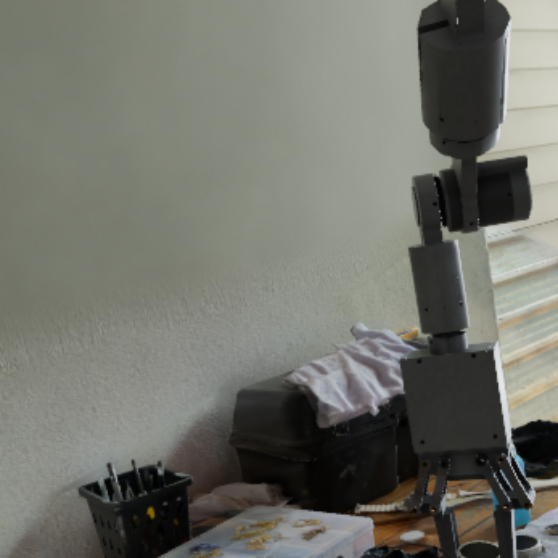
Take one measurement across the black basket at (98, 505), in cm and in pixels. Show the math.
True span ≈ 11.8 cm
Edge pixels: (96, 533), (187, 499)
Apparent span = √((187 − 96)² + (533 − 499)²) = 97 px
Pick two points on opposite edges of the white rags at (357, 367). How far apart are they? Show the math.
True span ≈ 10.2 cm
Edge pixels: (340, 345), (385, 403)
Apparent span = √((385 − 340)² + (403 − 345)²) = 73 px
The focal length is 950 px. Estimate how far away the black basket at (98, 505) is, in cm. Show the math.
Distance from the camera = focal length × true span ÷ apparent span = 950 × 11.8 ÷ 97 = 115.6 cm
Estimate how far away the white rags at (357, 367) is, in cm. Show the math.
Distance from the camera = focal length × true span ÷ apparent span = 950 × 10.2 ÷ 73 = 132.7 cm
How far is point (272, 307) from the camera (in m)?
1.425
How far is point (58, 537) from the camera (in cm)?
114.0
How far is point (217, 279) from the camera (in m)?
1.352
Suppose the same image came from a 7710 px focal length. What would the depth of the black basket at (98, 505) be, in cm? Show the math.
Distance from the camera = focal length × true span ÷ apparent span = 7710 × 11.8 ÷ 97 = 937.9 cm
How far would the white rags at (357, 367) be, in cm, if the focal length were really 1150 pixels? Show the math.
Distance from the camera = focal length × true span ÷ apparent span = 1150 × 10.2 ÷ 73 = 160.7 cm
